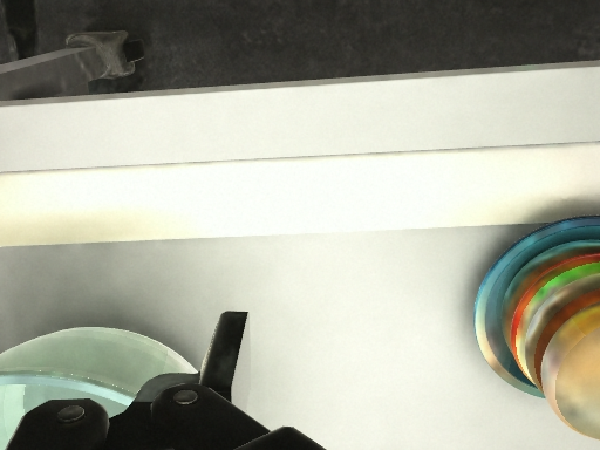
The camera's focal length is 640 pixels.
Compare the depth of the spot at pixel [358, 27] and the spot at pixel [120, 271]; which is closer to the camera? Reply in plain English.
Answer: The nearer to the camera, of the spot at pixel [358, 27] and the spot at pixel [120, 271], is the spot at pixel [120, 271].
does the camera sit more than 400 mm from the spot at pixel [588, 411]
Answer yes or no.
Answer: no
How far away does the spot at pixel [113, 19] sit from the point where this was shot, in mm? Reply in plain English.
Answer: From the lens, the spot at pixel [113, 19] is about 1023 mm away.
distance camera the spot at pixel [557, 402]
(in mm) Reply in plain English.
Answer: In this image, the depth of the spot at pixel [557, 402] is roughly 244 mm.
